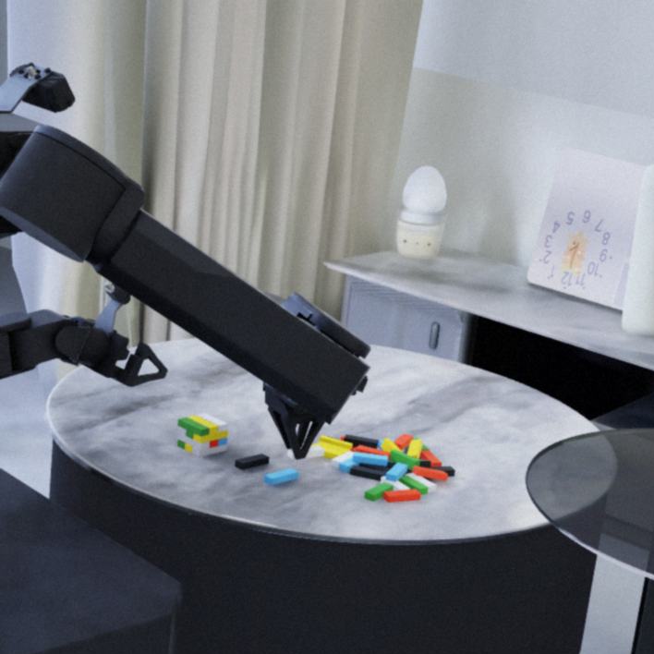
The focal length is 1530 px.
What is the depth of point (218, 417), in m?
2.366
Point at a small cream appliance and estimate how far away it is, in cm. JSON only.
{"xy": [417, 210], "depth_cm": 335.1}
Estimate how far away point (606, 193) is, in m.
3.212
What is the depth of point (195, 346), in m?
2.693
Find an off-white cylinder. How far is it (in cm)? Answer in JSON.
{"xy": [652, 313], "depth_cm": 297.7}
